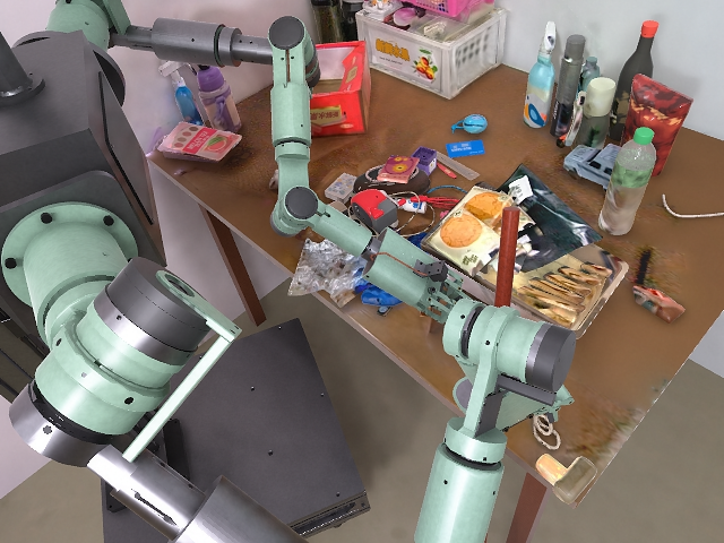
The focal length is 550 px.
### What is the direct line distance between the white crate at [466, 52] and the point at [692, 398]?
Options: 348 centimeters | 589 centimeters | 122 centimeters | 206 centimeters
122 centimeters

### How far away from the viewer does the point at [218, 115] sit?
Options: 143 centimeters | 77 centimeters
143 centimeters

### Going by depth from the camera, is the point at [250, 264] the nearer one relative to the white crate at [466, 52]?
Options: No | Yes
No

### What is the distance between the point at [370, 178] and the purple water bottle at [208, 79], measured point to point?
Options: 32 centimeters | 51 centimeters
51 centimeters

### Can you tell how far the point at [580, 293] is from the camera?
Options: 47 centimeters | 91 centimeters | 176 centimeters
91 centimeters

